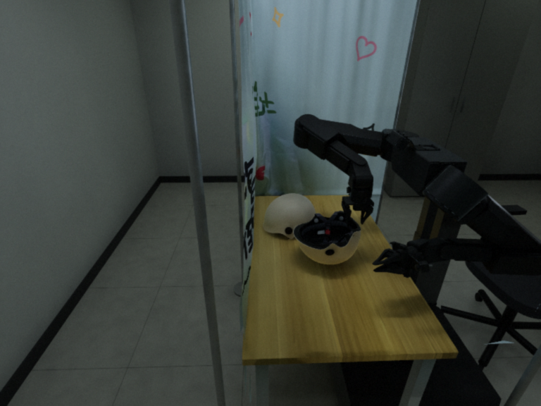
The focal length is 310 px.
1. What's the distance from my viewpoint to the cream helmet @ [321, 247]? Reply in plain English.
In this image, the depth of the cream helmet @ [321, 247] is roughly 3.6ft.
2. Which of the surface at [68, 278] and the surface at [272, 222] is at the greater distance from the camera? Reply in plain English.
For the surface at [68, 278] versus the surface at [272, 222], the deeper object is the surface at [68, 278].
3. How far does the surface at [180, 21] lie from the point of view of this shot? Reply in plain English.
The image puts the surface at [180, 21] at a depth of 1.4ft.
